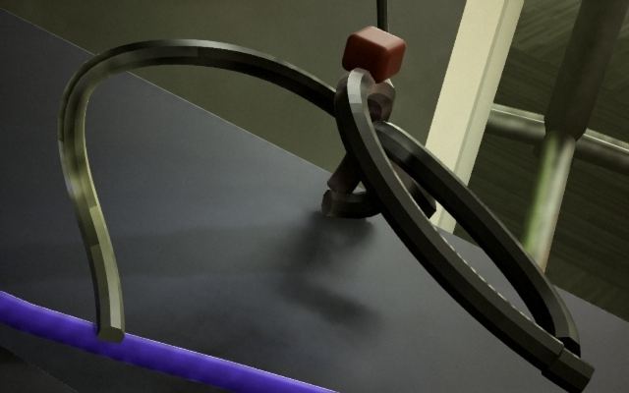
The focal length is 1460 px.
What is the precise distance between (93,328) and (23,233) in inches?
2.51

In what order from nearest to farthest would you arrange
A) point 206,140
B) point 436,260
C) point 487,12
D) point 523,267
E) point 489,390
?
point 436,260
point 523,267
point 489,390
point 206,140
point 487,12

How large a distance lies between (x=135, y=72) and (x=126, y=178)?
0.983 m

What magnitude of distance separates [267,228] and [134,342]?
0.284ft

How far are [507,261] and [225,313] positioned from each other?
0.222 ft

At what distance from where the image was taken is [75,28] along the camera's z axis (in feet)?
4.513

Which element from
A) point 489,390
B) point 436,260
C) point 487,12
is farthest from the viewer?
point 487,12

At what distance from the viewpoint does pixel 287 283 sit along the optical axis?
0.354m

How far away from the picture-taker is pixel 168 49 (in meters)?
0.299

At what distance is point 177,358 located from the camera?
0.971ft

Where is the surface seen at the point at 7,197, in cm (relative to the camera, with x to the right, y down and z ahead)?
(-7.6, 0.0, 36.0)

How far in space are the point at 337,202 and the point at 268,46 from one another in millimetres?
886

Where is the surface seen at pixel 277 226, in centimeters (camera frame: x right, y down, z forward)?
(-1.0, 0.8, 37.6)

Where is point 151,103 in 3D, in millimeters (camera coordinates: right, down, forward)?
(-47, -27, 420)

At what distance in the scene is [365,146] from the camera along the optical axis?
29.6 cm

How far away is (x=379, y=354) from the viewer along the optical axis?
0.337 metres

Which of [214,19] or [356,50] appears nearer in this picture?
[356,50]

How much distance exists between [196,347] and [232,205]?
0.212ft

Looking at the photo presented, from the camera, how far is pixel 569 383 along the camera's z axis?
0.926ft

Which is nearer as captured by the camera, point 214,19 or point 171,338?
point 171,338

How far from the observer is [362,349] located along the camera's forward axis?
337mm

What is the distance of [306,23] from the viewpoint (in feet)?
4.024

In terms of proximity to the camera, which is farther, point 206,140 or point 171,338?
point 206,140
